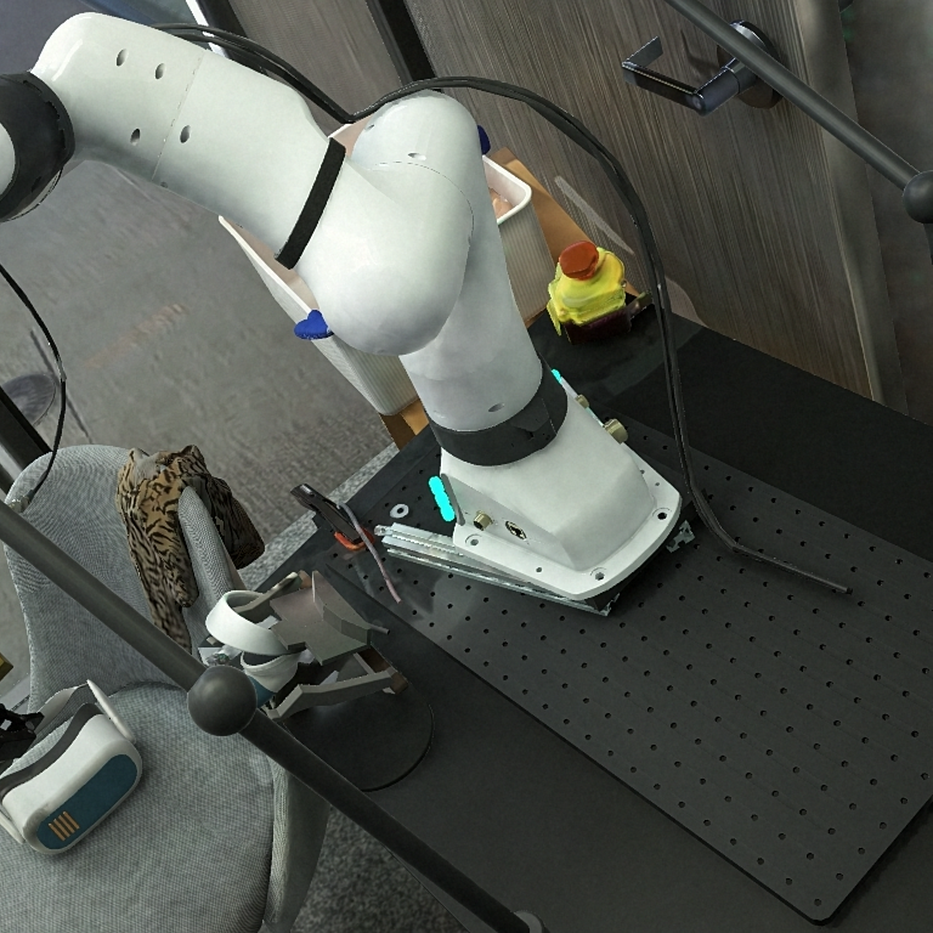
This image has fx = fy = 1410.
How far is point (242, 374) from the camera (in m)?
3.00
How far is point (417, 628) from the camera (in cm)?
132.4
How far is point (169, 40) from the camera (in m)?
1.04
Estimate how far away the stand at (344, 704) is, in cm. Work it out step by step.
Actual size ~ 20.4 cm
Edges: (261, 596), (402, 779)
Size in pixels = sqrt((402 - 261)**2 + (779 - 596)**2) = 231 px
Distance = focal length * actual size / size in pixels = 1410 * 20.4 / 231 = 124.5 cm
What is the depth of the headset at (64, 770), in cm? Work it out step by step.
Actual size ~ 19.1 cm
Edges: (4, 827), (121, 717)
Size in pixels = sqrt((121 - 4)**2 + (827 - 717)**2) = 161 px
Distance = focal length * actual size / size in pixels = 1410 * 19.1 / 161 = 167.3 cm
